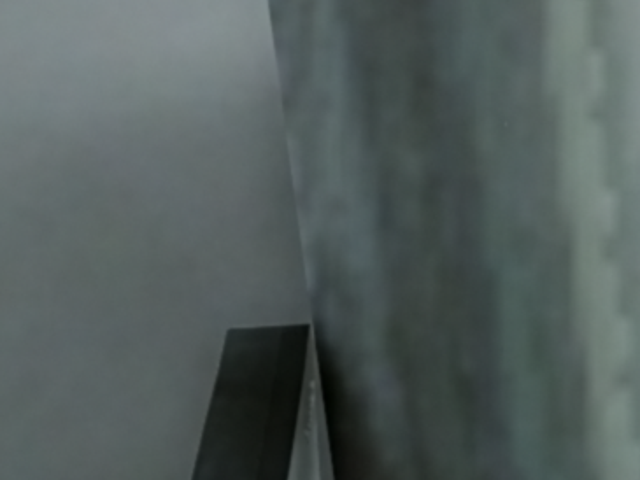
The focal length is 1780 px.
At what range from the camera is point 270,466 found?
13.2 centimetres

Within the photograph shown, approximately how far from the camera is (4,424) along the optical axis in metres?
0.200

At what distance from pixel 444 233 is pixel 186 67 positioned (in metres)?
0.091

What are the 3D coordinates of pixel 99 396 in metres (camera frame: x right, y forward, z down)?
(-0.025, 0.201, 0.018)

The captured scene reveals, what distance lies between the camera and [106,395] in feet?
0.658

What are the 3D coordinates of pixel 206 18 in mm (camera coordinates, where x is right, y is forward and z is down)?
(-14, 224, -27)

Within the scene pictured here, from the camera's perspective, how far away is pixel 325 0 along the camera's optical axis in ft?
0.495

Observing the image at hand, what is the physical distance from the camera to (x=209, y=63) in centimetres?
22.1

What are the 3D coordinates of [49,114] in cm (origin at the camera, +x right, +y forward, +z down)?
(-3.2, 21.9, -1.5)

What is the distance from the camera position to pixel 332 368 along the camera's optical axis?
0.490ft

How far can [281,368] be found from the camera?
5.79 inches

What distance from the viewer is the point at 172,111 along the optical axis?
0.714 ft

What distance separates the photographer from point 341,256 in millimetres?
147
